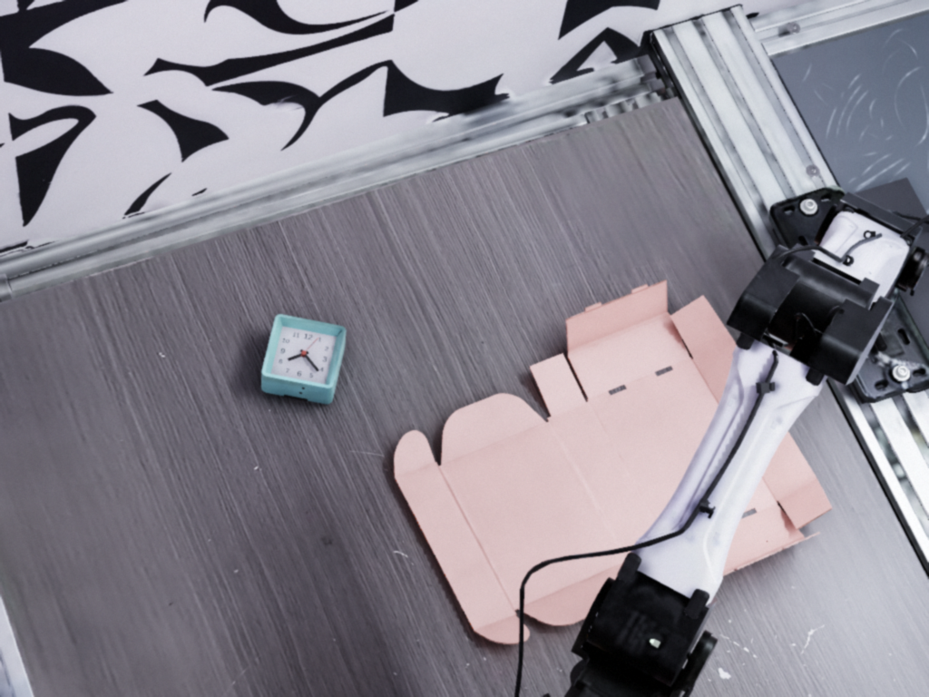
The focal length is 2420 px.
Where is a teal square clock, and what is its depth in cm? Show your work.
Location: (294, 348)
Opposite edges: (295, 399), (311, 319)
Span in the image = sqrt((311 - 295)**2 + (399 - 319)**2) = 82 px
Physical span ~ 6.7 cm
Depth = focal length * physical span / span in the image = 2420 * 6.7 / 82 = 197.7 cm
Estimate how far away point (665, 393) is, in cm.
202.9
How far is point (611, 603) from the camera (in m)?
1.659
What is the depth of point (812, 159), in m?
2.154
